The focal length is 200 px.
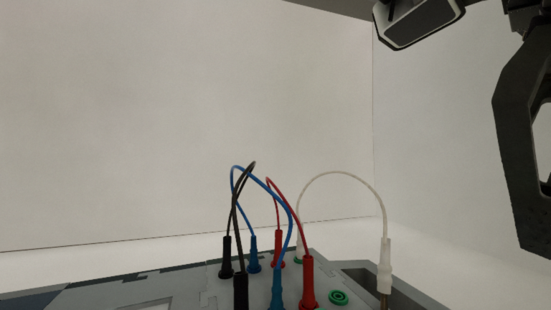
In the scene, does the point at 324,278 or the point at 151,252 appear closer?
the point at 324,278

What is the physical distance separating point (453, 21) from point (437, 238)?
478 millimetres

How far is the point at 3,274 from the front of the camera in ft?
1.01

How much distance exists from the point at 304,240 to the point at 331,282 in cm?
6.5

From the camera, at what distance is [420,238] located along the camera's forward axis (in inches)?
17.88

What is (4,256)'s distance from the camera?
365mm

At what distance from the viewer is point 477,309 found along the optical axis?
240 millimetres

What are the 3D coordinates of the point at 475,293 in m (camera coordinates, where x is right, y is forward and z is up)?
(0.265, 0.270, -0.183)

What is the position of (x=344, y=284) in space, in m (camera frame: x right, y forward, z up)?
(0.053, 0.157, -0.100)

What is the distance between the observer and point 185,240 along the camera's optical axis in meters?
0.44

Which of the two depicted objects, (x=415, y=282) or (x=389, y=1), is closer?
(x=389, y=1)

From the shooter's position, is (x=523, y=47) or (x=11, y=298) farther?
(x=11, y=298)

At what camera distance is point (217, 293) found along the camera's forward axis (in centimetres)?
14.6

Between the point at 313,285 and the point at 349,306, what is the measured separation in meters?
0.03

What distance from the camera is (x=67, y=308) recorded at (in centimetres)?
13.1

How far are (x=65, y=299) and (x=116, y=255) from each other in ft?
0.94

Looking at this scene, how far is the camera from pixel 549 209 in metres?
0.08
